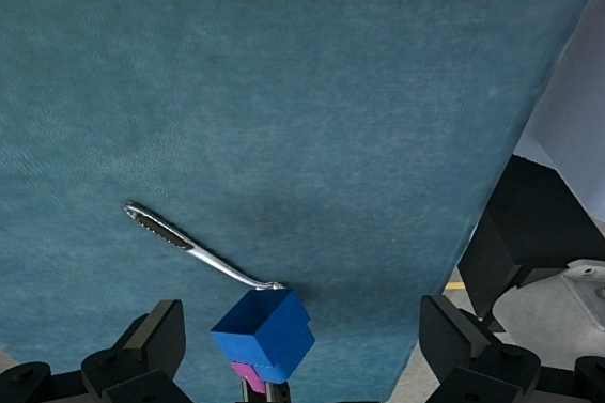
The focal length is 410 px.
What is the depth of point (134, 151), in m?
0.388
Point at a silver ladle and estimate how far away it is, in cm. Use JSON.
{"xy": [145, 222], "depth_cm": 44.8}
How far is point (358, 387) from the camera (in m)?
0.847
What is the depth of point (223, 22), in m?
0.302
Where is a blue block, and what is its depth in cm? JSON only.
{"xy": [265, 324], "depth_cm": 34.1}
